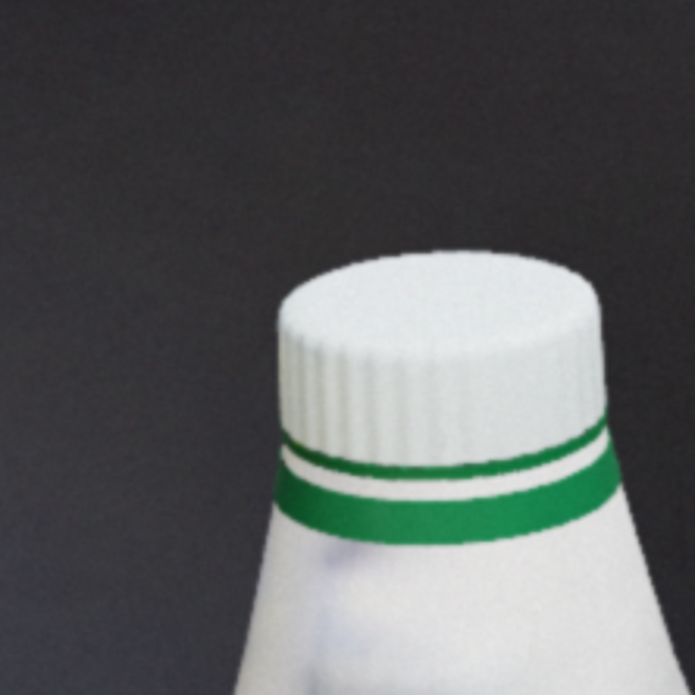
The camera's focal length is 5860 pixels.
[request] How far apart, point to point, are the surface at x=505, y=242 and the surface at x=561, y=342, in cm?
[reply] 30.6 cm
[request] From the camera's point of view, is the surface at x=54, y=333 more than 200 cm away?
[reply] Nope
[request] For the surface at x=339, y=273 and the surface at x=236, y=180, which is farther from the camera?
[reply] The surface at x=236, y=180
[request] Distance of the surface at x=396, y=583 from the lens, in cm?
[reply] 64.3 cm
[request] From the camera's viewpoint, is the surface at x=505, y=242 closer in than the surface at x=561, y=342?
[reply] Nope
